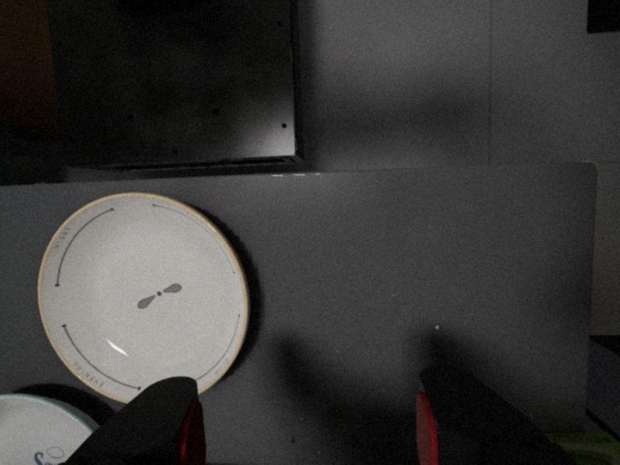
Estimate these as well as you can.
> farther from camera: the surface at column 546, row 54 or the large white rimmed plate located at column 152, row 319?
The surface at column 546, row 54
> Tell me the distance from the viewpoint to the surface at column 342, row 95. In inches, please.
42.0 inches
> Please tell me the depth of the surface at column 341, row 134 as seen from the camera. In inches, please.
42.6 inches
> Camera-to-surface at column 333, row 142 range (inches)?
42.7 inches
